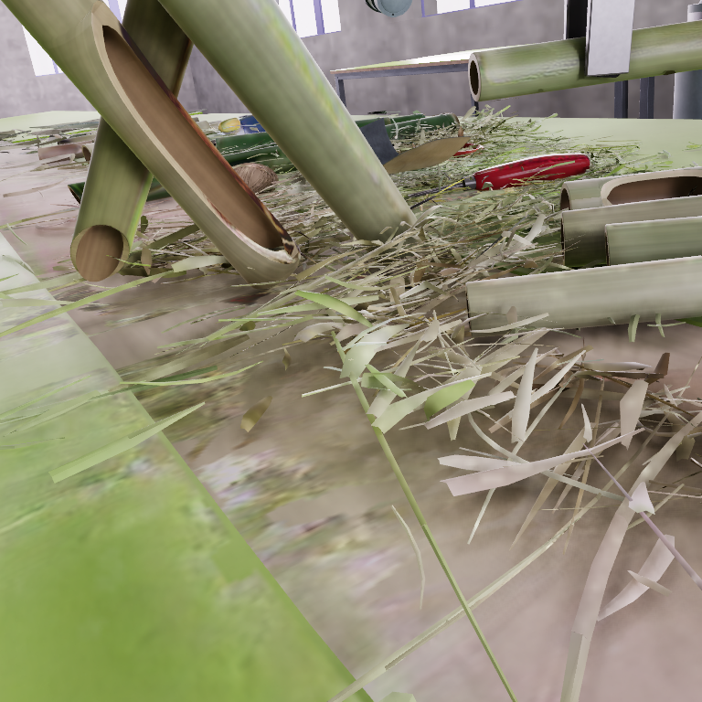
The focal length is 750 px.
Prompt: what's the gap in depth from point x=660, y=370 to the pale green bamboo tube @ x=524, y=70
Report lengths in inches.
Response: 9.4

Prompt: I'd like to know which is nearer the camera: point x=400, y=478 or point x=129, y=240.
Response: point x=400, y=478

Prompt: Work out how far point x=342, y=560 is from the camera's viewpoint. Report lengths in inches.
Response: 7.9

